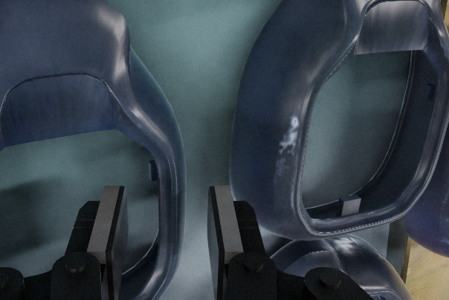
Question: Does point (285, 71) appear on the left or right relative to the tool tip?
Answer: Right

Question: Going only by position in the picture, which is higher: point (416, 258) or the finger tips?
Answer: The finger tips

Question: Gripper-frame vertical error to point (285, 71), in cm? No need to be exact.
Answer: 4 cm up

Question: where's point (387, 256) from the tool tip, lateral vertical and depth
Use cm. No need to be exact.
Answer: 11 cm right; 8 cm down; 8 cm forward

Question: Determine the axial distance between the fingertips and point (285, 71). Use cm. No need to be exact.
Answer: 3 cm

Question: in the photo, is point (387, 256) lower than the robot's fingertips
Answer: Yes

